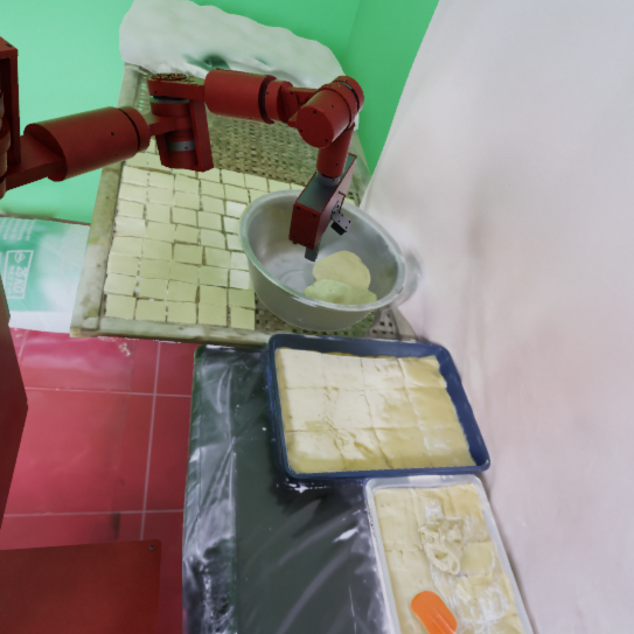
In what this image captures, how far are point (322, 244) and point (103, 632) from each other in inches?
34.93

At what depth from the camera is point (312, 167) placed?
1.278 metres

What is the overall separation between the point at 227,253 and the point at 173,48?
64.8cm

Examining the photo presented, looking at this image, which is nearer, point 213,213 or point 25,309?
point 213,213

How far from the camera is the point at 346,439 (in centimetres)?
76.7

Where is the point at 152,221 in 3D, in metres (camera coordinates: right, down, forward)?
(-0.294, -0.171, 0.986)

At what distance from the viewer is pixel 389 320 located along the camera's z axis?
988 mm

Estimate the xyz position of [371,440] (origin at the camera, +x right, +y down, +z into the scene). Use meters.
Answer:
(0.086, 0.193, 0.781)

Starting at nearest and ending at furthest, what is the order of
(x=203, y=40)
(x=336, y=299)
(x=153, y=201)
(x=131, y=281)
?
1. (x=131, y=281)
2. (x=336, y=299)
3. (x=153, y=201)
4. (x=203, y=40)

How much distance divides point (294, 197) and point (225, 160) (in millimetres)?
299

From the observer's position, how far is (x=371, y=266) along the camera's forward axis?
99.3 cm

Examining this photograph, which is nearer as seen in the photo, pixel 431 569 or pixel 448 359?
pixel 431 569

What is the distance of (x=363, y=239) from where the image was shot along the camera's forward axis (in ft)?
3.279

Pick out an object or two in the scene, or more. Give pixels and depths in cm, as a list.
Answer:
- blue tray (422, 350): 92.3 cm
- woven rack (237, 141): 125.6 cm
- pale yellow dough round (352, 269): 101.6 cm
- pale yellow dough squares (126, 260): 90.2 cm
- orange spatula (436, 622): 60.2 cm

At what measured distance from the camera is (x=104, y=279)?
2.809 feet

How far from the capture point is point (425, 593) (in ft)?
2.062

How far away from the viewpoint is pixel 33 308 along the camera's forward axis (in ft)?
5.459

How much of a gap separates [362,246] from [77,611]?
3.029 ft
